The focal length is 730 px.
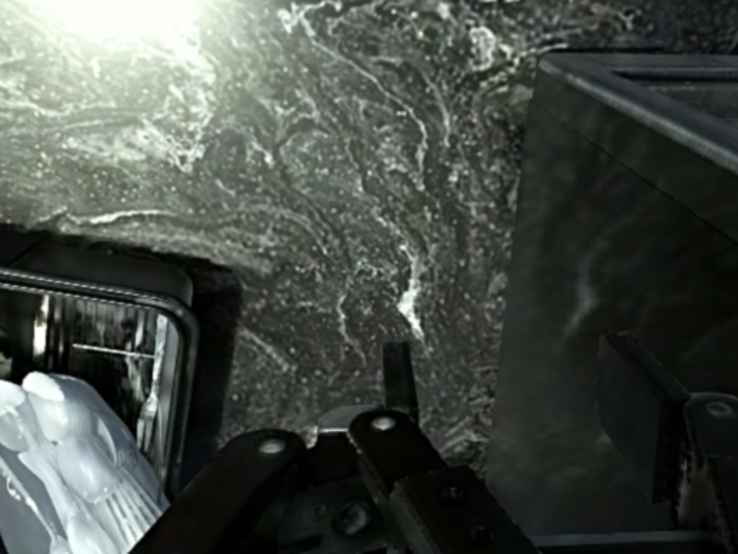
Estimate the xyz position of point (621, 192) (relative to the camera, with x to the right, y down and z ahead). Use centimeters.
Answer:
(11.3, -3.8, 32.8)

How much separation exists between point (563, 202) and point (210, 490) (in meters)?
0.333

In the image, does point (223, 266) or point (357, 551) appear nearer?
point (357, 551)

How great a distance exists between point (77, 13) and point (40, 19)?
22mm

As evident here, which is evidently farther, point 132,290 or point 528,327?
point 528,327

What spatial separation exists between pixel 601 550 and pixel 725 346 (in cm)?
17.6

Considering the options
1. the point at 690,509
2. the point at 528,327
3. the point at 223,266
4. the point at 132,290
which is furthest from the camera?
the point at 223,266

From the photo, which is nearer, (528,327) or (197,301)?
(528,327)

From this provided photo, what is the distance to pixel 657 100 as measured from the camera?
311 millimetres

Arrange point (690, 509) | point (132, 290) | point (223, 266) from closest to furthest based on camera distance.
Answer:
point (690, 509) < point (132, 290) < point (223, 266)

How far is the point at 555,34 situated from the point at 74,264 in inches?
13.35

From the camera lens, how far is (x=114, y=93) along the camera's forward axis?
1.521ft

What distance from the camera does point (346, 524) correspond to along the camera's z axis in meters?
0.122

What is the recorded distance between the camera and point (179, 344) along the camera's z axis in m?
0.450

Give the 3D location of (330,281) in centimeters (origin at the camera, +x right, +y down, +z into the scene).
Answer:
(-2.8, 0.4, 52.7)

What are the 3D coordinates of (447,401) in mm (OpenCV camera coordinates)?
(63, 100, 578)

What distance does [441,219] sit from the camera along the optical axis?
51.4 cm

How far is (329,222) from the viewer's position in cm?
50.9

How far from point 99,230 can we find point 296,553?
424 mm

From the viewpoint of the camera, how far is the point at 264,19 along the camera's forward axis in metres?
0.453

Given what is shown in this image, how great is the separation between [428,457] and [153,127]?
40.9 centimetres

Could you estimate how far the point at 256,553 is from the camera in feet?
0.327

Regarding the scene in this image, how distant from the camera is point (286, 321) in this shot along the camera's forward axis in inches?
21.16
